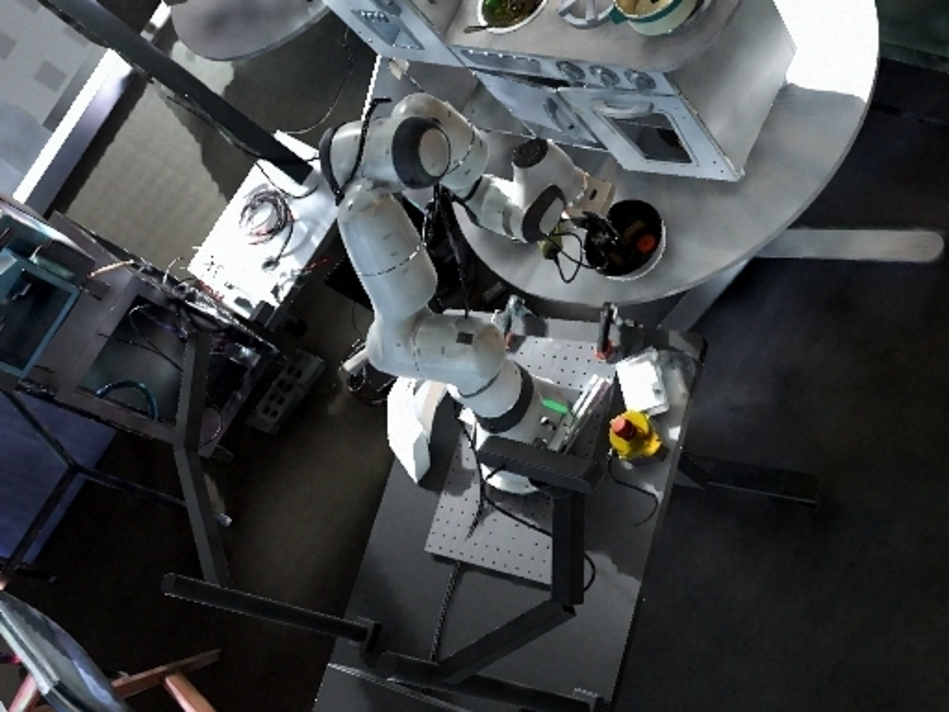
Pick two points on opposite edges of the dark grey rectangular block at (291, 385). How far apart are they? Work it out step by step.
Real size: about 31.1 cm
Edges: (260, 430), (313, 355)
Size in the image = sqrt((313 - 260)^2 + (430 - 355)^2) = 92 px
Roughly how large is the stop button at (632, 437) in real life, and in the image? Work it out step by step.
Real size: about 9.9 cm
Edges: (610, 435), (667, 442)
Size in the image = sqrt((667 - 610)^2 + (442 - 435)^2) = 57 px
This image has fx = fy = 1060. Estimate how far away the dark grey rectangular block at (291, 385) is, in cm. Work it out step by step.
Depth = focal length * real size / size in the image = 1060 * 31.1 / 92 = 358.3 cm
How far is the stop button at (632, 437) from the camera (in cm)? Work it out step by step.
Depth = focal length * real size / size in the image = 1060 * 9.9 / 57 = 184.1 cm
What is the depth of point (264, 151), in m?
3.60
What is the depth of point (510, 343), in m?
2.10
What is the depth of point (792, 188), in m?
2.02
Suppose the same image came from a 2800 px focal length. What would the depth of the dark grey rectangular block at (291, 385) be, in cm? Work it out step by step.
Depth = focal length * real size / size in the image = 2800 * 31.1 / 92 = 946.5 cm
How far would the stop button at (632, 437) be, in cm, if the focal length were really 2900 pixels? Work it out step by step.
Depth = focal length * real size / size in the image = 2900 * 9.9 / 57 = 503.7 cm
